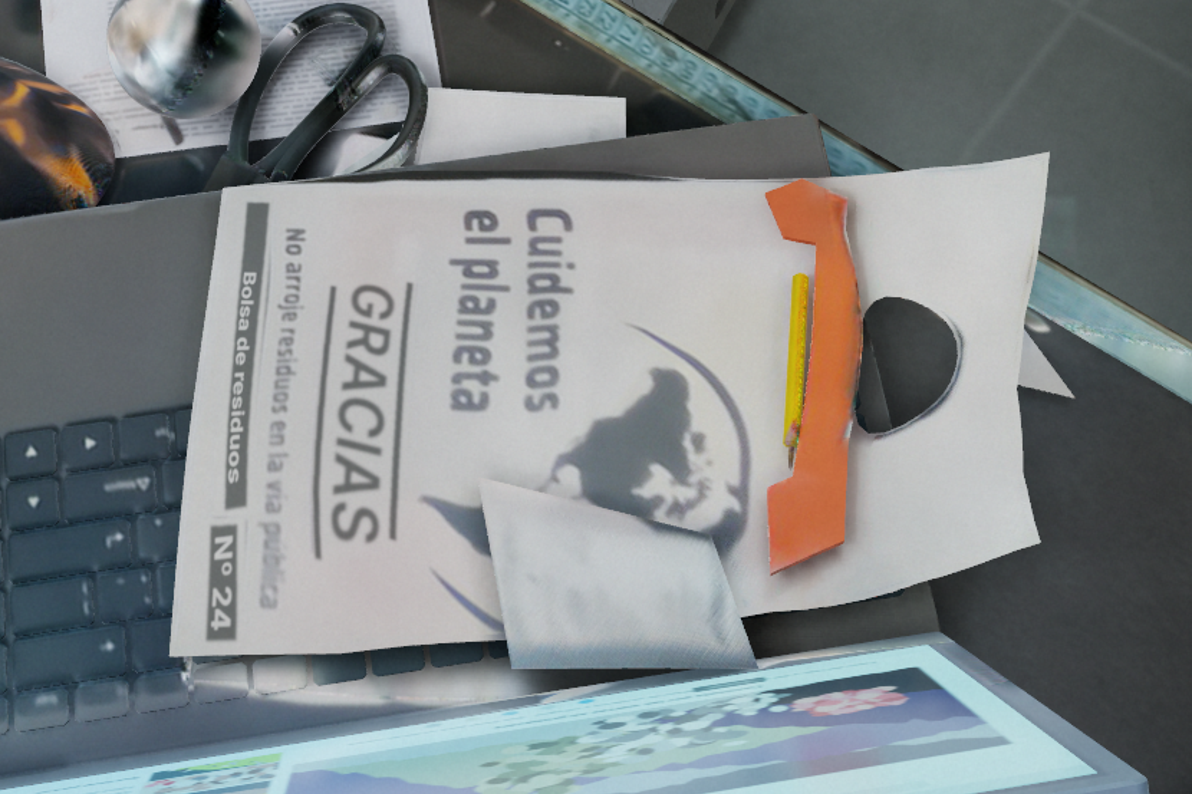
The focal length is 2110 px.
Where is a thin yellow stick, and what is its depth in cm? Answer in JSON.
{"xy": [797, 307], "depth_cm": 73.3}
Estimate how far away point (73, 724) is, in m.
0.68
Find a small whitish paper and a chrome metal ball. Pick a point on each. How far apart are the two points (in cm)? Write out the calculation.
Small whitish paper: pixel (664, 613), depth ≈ 67.8 cm
Chrome metal ball: pixel (178, 15), depth ≈ 76.2 cm
Difference across the image ≈ 27.1 cm
Depth difference = 76.2 − 67.8 = 8.4 cm
Straight-line distance = √(difference across the image² + depth difference²) = √(27.1² + 8.4²) = 28.4 cm
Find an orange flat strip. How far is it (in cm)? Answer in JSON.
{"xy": [832, 395], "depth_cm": 71.7}
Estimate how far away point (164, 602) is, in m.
0.69
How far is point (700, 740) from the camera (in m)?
0.59
